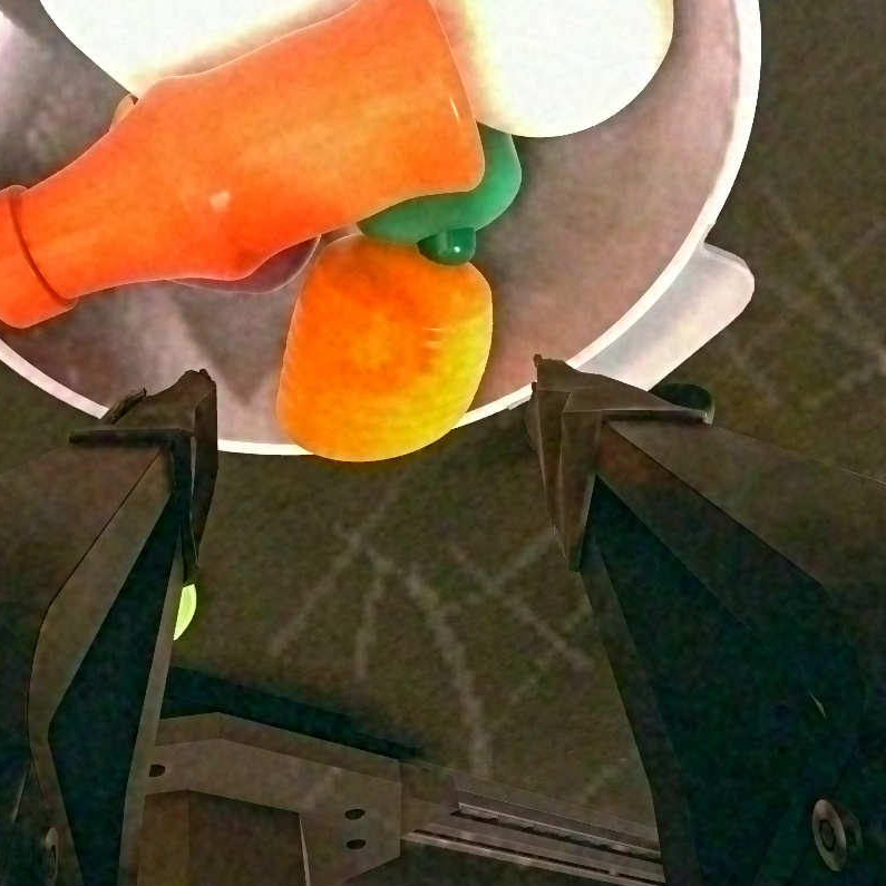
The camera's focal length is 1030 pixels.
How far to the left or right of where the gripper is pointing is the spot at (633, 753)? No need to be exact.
right: 14 centimetres

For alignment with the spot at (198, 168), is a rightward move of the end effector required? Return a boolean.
false

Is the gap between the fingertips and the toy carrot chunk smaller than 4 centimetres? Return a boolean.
true

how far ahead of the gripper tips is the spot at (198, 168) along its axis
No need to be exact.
1 centimetre

